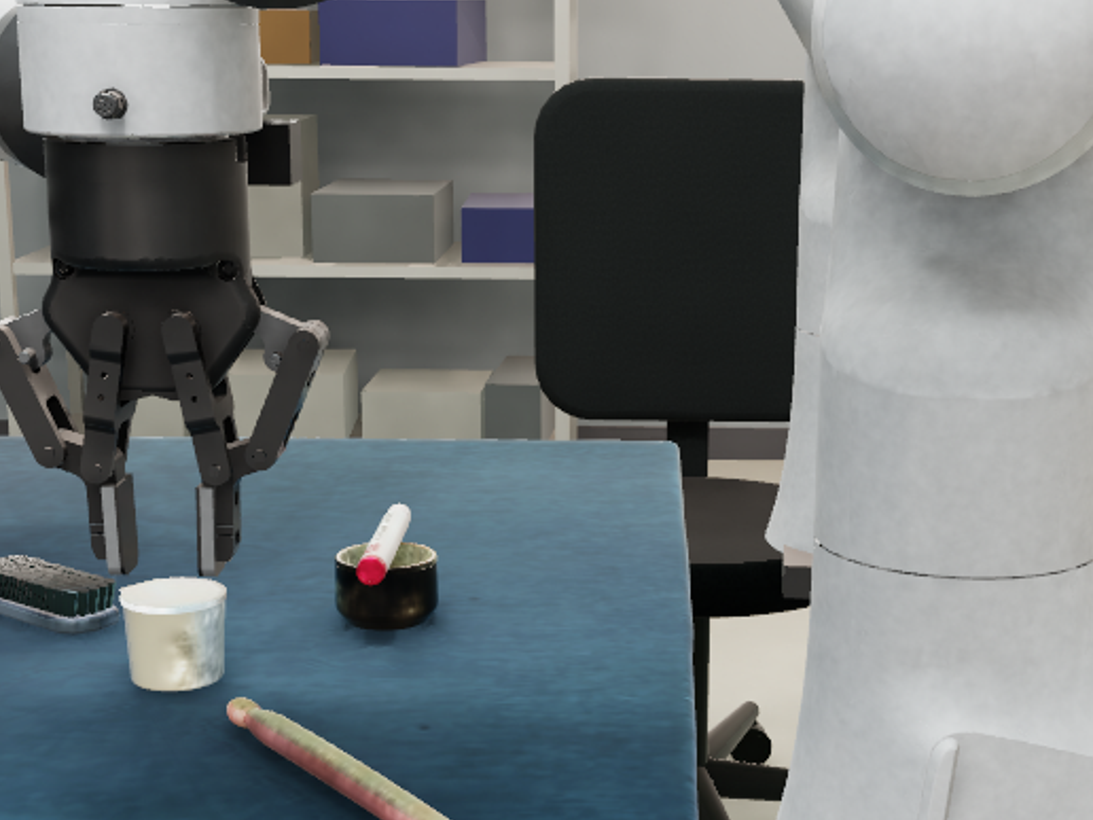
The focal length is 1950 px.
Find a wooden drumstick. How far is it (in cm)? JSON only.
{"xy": [342, 768], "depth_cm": 88.5}
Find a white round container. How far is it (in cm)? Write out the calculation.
Location: (172, 653)
Opposite edges: (127, 649), (224, 645)
Span in the image = √((224 - 127)² + (649 - 645)²) = 97 px
Real span ≈ 5.0 cm
Depth = focal length · real span / span in the image = 1950 · 5.0 / 97 = 100.5 cm
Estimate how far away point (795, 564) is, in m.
1.20
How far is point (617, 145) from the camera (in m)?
2.63
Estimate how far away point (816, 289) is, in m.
1.20
